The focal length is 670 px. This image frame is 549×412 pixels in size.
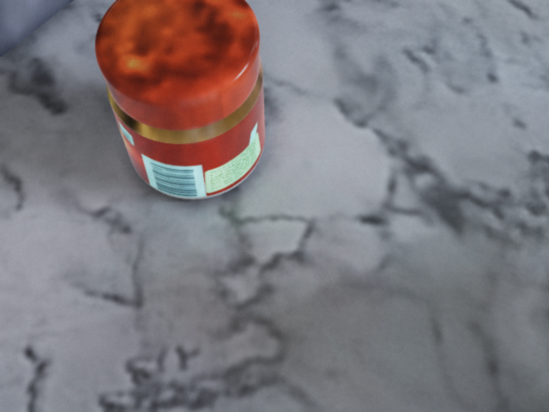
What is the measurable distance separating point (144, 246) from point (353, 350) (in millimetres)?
70

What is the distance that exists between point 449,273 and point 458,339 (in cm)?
2.0

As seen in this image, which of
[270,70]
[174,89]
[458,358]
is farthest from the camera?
[270,70]

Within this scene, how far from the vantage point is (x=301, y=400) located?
7.21 inches

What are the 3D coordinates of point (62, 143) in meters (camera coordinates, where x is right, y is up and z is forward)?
(-0.071, 0.021, 0.223)

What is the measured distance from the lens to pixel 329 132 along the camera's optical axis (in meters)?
0.22

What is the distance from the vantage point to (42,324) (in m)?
0.20

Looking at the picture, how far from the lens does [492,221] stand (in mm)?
206

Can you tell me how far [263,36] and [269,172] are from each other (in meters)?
0.06

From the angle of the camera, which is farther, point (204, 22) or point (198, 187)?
point (198, 187)

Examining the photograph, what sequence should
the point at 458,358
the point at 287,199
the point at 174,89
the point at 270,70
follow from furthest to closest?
the point at 270,70 > the point at 287,199 > the point at 458,358 > the point at 174,89

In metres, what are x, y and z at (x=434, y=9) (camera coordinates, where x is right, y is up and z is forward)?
(0.059, 0.072, 0.246)

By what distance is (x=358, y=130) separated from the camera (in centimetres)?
22.3

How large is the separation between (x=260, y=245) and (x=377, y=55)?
8.4 cm

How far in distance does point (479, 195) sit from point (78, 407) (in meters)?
0.14

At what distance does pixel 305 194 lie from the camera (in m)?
0.21

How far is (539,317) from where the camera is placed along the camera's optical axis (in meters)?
0.19

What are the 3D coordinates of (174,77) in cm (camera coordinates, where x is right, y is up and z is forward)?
(-2.5, 3.2, 16.9)

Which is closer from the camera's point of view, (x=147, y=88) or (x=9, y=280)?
(x=147, y=88)

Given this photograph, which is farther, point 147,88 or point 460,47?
point 460,47

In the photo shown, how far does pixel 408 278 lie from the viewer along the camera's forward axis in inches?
7.82

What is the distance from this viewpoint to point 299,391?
7.25 inches

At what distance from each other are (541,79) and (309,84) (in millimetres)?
80
